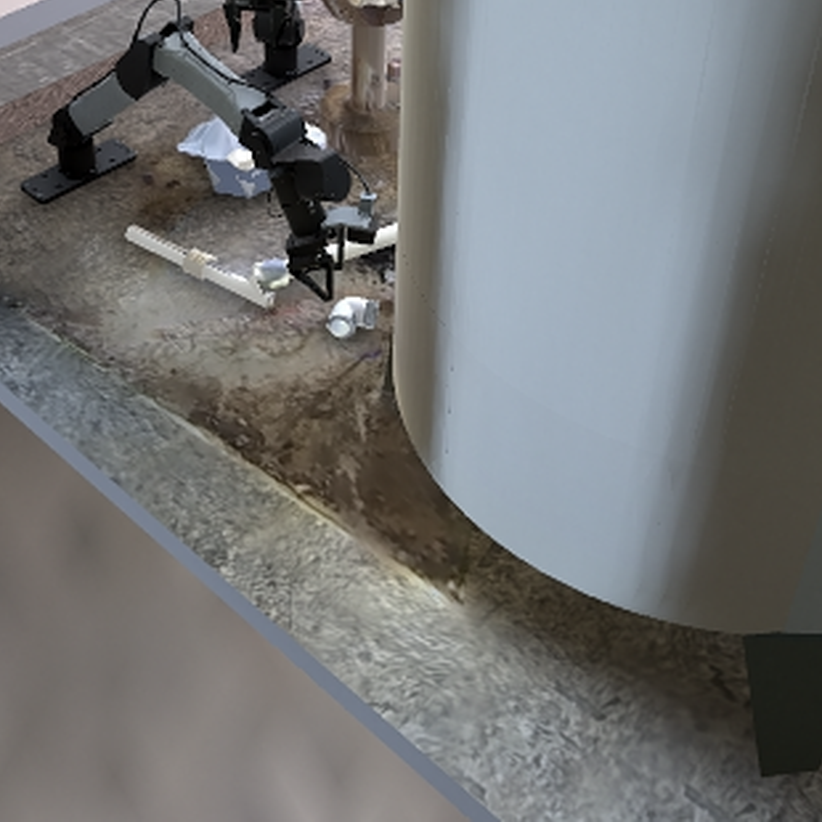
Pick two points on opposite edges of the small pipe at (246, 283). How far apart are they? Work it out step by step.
Actual size ≈ 11.5 cm
Endpoints: (214, 283), (288, 283)
Size in the image = 288 - 214 = 74 px
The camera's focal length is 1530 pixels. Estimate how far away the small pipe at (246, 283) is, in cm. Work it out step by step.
Depth = focal length * actual size / size in the image = 1530 * 11.5 / 74 = 237.8 cm
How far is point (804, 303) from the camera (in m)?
1.343
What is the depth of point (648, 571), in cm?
162.5
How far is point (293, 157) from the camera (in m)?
2.163
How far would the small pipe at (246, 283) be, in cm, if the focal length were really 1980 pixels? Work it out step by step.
Depth = focal length * actual size / size in the image = 1980 * 11.5 / 74 = 307.7 cm
